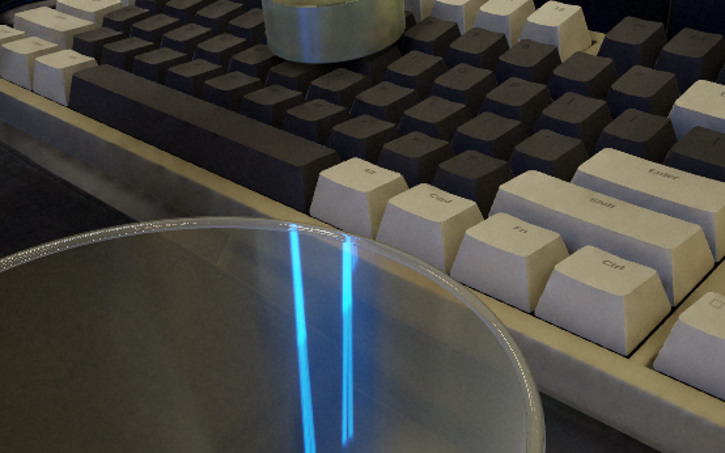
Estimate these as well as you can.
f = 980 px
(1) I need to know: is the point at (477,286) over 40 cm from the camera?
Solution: nope
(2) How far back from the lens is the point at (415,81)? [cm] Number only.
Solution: 29.4
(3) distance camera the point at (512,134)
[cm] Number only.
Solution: 26.2
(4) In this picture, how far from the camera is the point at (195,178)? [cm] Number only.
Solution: 27.9
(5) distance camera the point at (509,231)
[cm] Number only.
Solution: 22.3
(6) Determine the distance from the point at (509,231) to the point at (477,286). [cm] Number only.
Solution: 1.4
